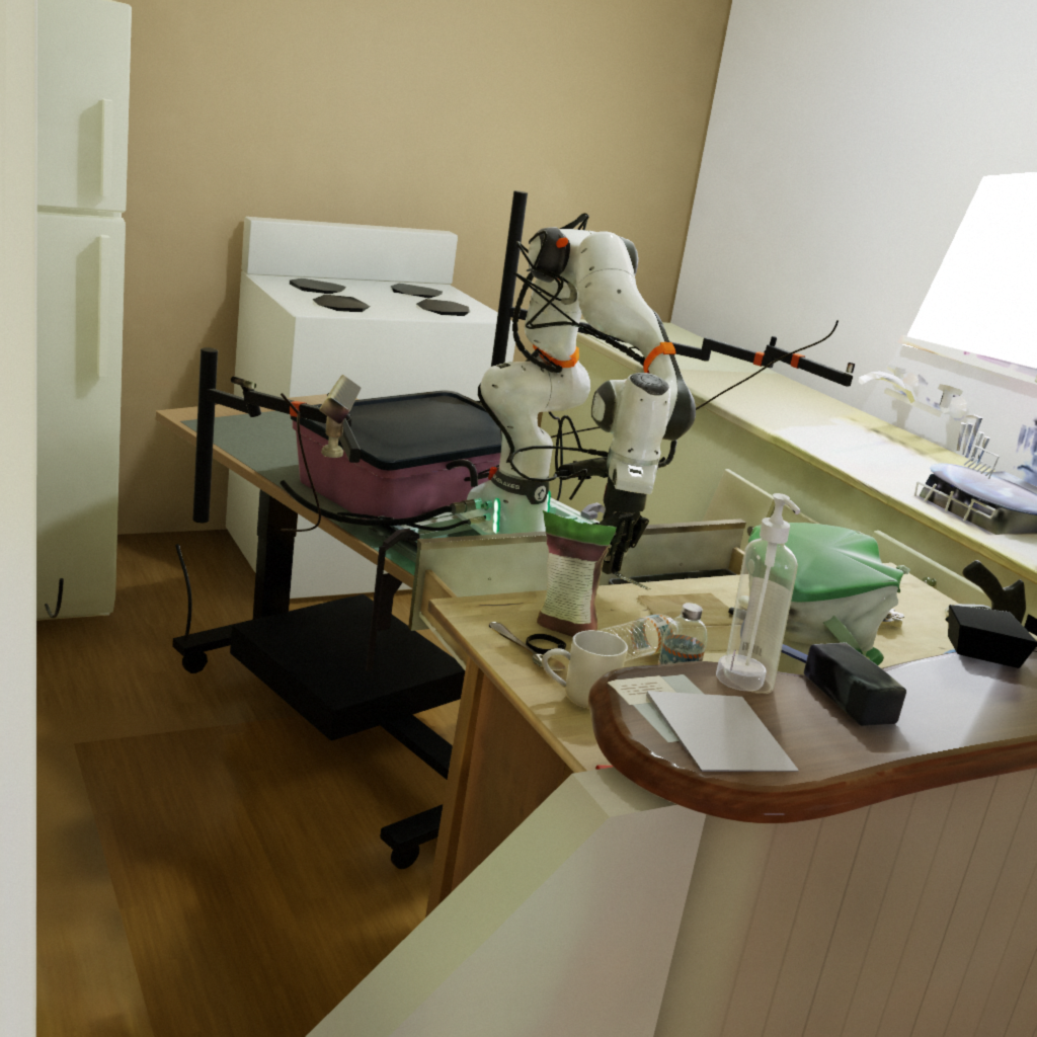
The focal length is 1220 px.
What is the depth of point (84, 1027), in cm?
225.6
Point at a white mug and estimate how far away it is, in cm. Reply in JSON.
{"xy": [604, 649], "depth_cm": 184.1}
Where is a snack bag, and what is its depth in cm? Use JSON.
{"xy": [582, 571], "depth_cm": 198.3}
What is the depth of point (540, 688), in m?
1.847
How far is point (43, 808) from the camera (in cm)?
282.7
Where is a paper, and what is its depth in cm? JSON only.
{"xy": [715, 724], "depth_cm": 149.3}
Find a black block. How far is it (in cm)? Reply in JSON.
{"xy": [844, 675], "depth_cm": 157.9}
